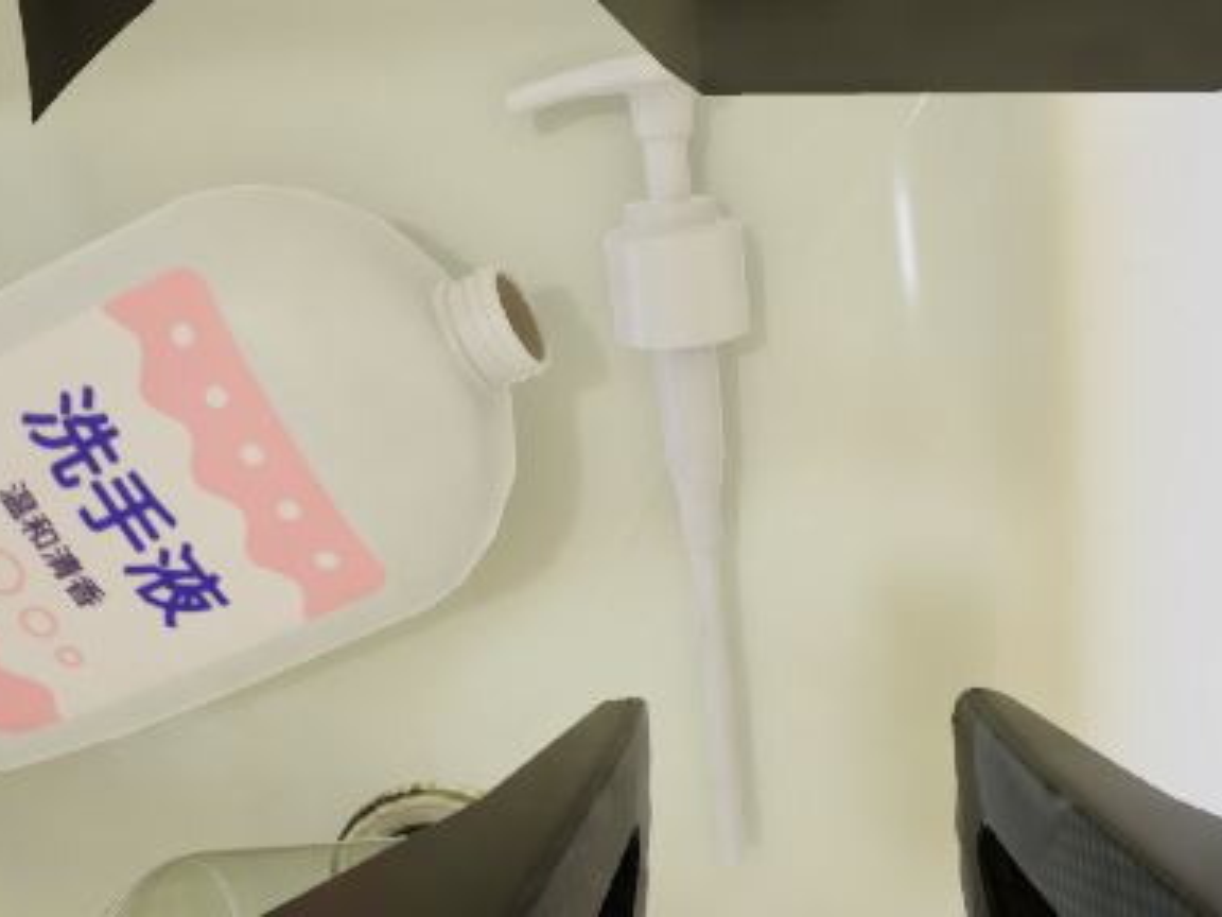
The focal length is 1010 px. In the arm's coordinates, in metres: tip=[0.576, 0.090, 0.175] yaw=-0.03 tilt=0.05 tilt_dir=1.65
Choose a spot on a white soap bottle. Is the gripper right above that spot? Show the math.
White soap bottle: at (224, 533)
Spot straight below the gripper: (773, 415)
Offset right in the image ≈ -0.104 m
Offset up in the image ≈ -0.009 m
Image right, in the arm's axes = (cos(yaw), sin(yaw)) = (cos(-0.03), sin(-0.03)) = (1.000, -0.030)
Image up, in the arm's axes = (-sin(yaw), cos(yaw)) = (0.030, 1.000)
Move = offset right × image right + offset up × image up = -0.104 × (1.000, -0.030) + (-0.009) × (0.030, 1.000) = (-0.104, -0.006) m
Target = tip + move = (0.576, 0.090) + (-0.104, -0.006) = (0.472, 0.084) m
Length of the move = √((-0.104)² + (-0.006)²) = 0.104 m
Lined up (within 0.02 m)? 0.104 ≥ 0.02, so no
